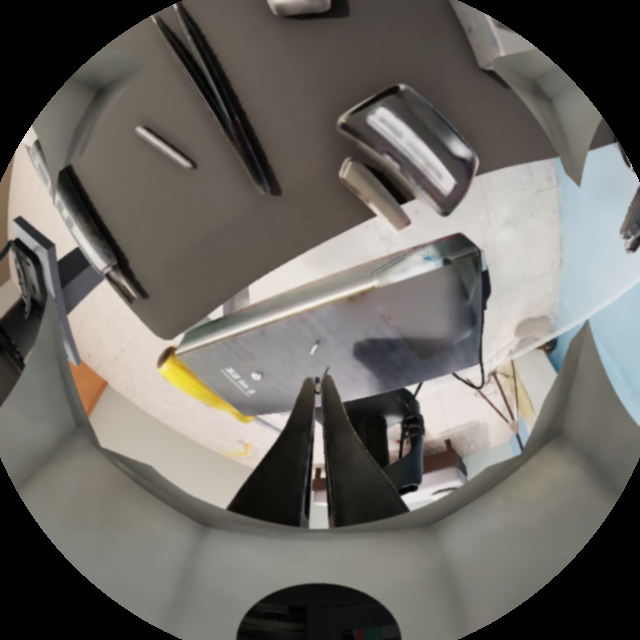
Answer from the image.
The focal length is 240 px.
(1) Report the point-to-point distance between the black tweezers at pixel column 252, row 163 and the grey case sleeve at pixel column 428, row 284. Answer in a sentence.
Solution: Measured in 3D, the distance from the black tweezers at pixel column 252, row 163 to the grey case sleeve at pixel column 428, row 284 is 103mm.
(2) Report the point-to-point distance between point column 221, row 199 and point column 322, row 167. Answer in a sentence.
Solution: Measured in 3D, the distance from point column 221, row 199 to point column 322, row 167 is 56mm.
(3) Report the point-to-point distance between point column 335, row 163 and point column 297, row 70. Answer in a sentence.
Solution: Measured in 3D, the distance from point column 335, row 163 to point column 297, row 70 is 54mm.
